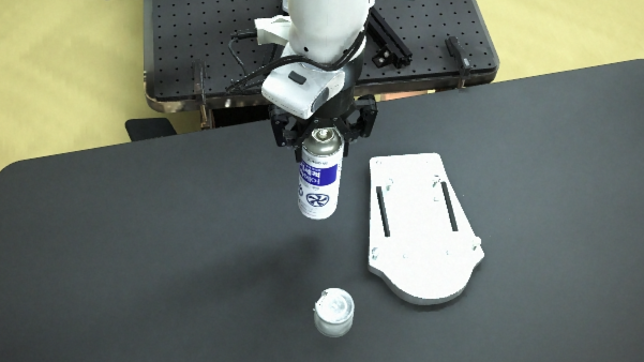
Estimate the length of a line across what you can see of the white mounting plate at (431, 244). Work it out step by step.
Actual size ≈ 16.9 cm
Edge pixels: (368, 229), (472, 229)
Size in the image = 472 - 368 = 104 px
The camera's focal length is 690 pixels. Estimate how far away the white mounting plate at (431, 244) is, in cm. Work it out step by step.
Distance from the camera = focal length * actual size / size in the image = 690 * 16.9 / 104 = 112.1 cm
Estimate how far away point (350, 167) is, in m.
1.22
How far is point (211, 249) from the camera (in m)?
1.13
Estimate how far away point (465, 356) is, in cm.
103.4
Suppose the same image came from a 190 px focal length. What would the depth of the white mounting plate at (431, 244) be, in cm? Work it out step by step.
Distance from the camera = focal length * actual size / size in the image = 190 * 16.9 / 104 = 30.9 cm
